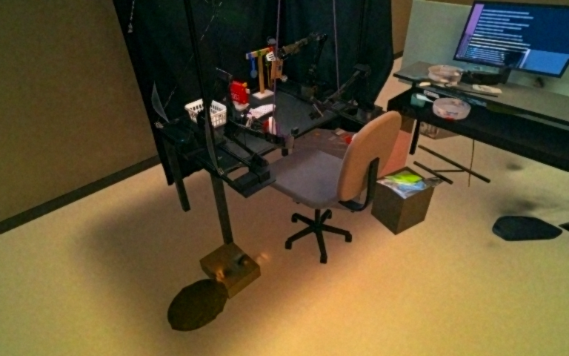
closer to viewer the hanging stand located at (x=262, y=93) vs point (x=178, y=12): point (x=178, y=12)
sensor-to-dark open-topped box located at (x=383, y=202) distance: 2.5 m
Euclidean distance the dark open-topped box located at (x=383, y=202) to the hanging stand located at (x=262, y=93): 1.3 m
closer to camera (point (x=158, y=101) vs point (x=309, y=6)): point (x=158, y=101)
lens-to-bowl located at (x=454, y=74) distance: 2.3 m
